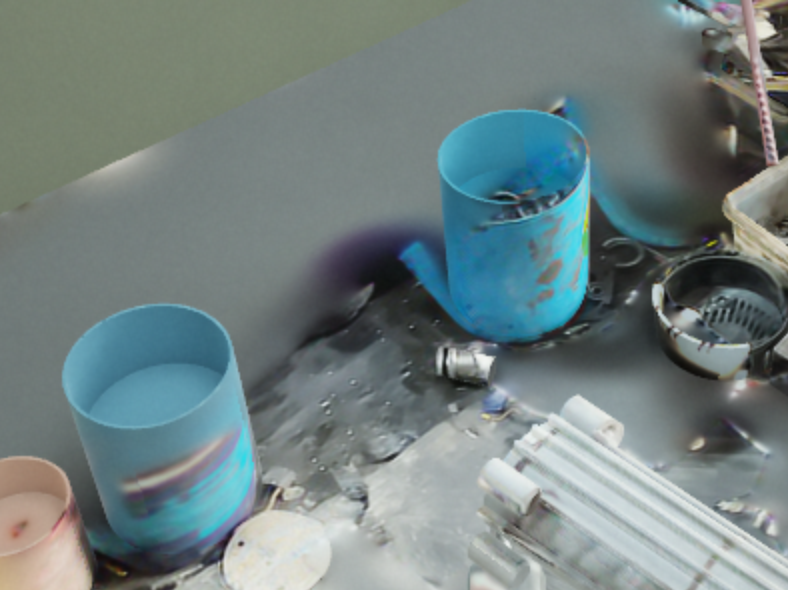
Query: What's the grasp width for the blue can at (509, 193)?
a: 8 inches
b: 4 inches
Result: b
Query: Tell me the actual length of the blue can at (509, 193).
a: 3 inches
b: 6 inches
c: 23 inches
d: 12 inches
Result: b
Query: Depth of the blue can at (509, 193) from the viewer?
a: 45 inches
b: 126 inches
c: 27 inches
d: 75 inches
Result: a
